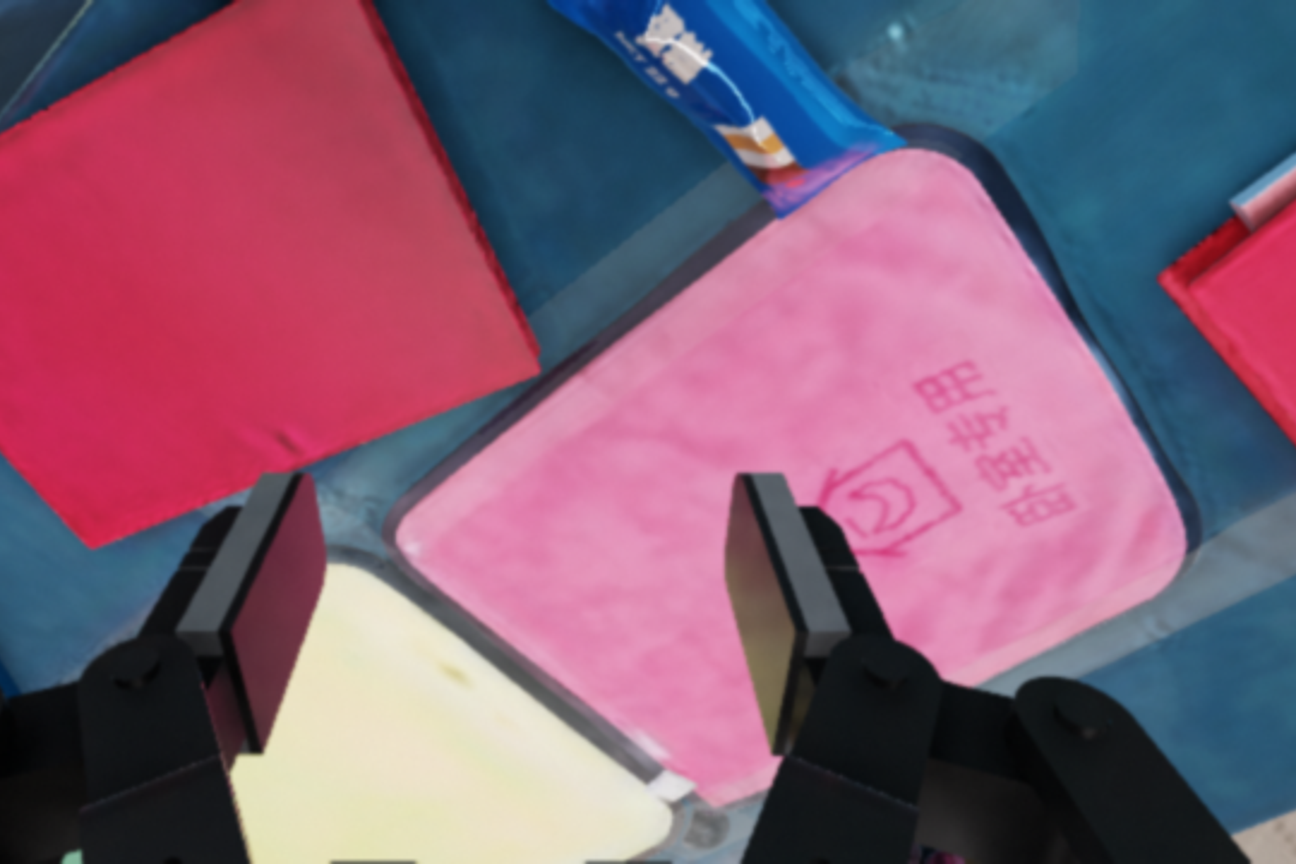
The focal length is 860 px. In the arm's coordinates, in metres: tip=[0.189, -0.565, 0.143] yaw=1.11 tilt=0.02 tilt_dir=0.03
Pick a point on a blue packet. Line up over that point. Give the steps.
Blue packet: at (802, 145)
Going straight down, the gripper lands at: (535, 175)
Gap right in the image ~ 0.082 m
Gap up in the image ~ 0.023 m
Image right, in the arm's axes = (cos(yaw), sin(yaw)) = (cos(1.11), sin(1.11)) = (0.445, 0.896)
Image up, in the arm's axes = (-sin(yaw), cos(yaw)) = (-0.896, 0.445)
Move = gap right * image right + gap up * image up = 0.082 * (0.445, 0.896) + 0.023 * (-0.896, 0.445) = (0.016, 0.084) m
Goal = tip + move = (0.189, -0.565) + (0.016, 0.084) = (0.205, -0.481) m
Distance to move = sqrt(0.016**2 + 0.084**2) = 0.086 m
Lined up before moving (within 0.02 m)? 0.086 >= 0.02, so no
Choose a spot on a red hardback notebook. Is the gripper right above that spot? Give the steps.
Red hardback notebook: at (128, 322)
Going straight down, the gripper lands at: (535, 175)
Gap right in the image ~ -0.152 m
Gap up in the image ~ -0.049 m
Image right, in the arm's axes = (cos(yaw), sin(yaw)) = (cos(1.11), sin(1.11)) = (0.445, 0.896)
Image up, in the arm's axes = (-sin(yaw), cos(yaw)) = (-0.896, 0.445)
Move = gap right * image right + gap up * image up = -0.152 * (0.445, 0.896) + (-0.049) * (-0.896, 0.445) = (-0.024, -0.158) m
Goal = tip + move = (0.189, -0.565) + (-0.024, -0.158) = (0.165, -0.723) m
Distance to move = sqrt((-0.024)**2 + (-0.158)**2) = 0.160 m
Lined up (within 0.02 m)? 0.160 >= 0.02, so no
